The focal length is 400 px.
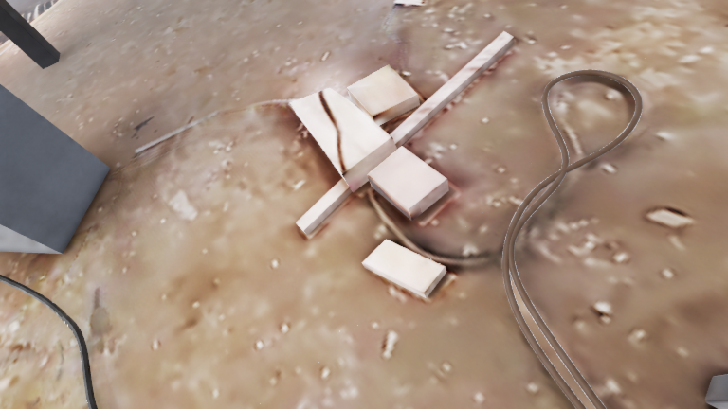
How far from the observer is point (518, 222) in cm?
38.7

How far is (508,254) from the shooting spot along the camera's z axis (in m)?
0.374

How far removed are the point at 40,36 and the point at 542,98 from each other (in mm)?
971

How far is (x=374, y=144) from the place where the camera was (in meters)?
0.444

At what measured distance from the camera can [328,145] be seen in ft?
1.522

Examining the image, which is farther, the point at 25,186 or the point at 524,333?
the point at 25,186

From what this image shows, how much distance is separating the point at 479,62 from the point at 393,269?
0.293 meters

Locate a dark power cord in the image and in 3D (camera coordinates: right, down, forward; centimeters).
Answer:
(84, 360), at (-29.0, 16.2, 41.6)

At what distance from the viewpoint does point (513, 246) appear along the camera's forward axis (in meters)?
0.376

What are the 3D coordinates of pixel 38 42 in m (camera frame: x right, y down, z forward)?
(-0.658, -0.329, 0.811)

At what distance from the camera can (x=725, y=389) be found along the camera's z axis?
0.268m

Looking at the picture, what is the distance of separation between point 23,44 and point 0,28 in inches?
1.54

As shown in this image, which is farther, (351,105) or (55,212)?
(55,212)

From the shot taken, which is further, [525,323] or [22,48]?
[22,48]

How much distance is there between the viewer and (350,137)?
0.460 m

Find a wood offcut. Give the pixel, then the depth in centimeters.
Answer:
(400,189), 41.8 centimeters

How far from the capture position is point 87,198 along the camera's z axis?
0.565 m

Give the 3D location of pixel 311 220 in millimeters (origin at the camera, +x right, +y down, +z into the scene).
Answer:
(-58, 17, 445)

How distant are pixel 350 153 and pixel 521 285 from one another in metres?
0.221
